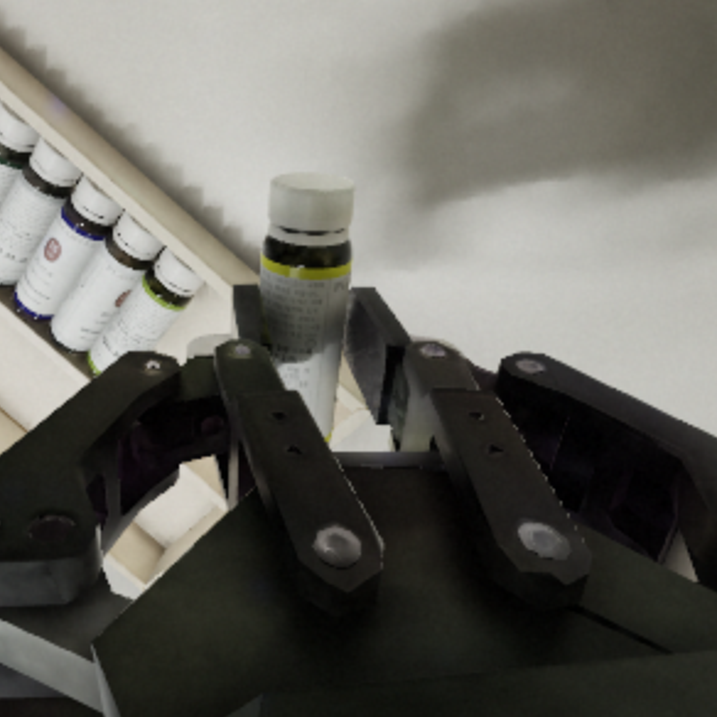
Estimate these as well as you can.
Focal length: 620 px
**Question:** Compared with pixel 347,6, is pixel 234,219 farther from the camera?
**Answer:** Yes

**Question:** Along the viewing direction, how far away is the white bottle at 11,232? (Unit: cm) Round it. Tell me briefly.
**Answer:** Relative to the camera, the white bottle at 11,232 sits at a depth of 24 cm.

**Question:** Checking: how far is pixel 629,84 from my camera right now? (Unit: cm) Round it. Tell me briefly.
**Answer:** In this image, the depth of pixel 629,84 is roughly 21 cm.

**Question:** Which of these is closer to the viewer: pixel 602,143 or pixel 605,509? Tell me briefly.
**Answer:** From the camera's viewpoint, the closer of pixel 602,143 and pixel 605,509 is pixel 605,509.

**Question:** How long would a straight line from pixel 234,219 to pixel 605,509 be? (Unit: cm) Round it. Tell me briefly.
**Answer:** As the crow flies, pixel 234,219 to pixel 605,509 is 18 cm.

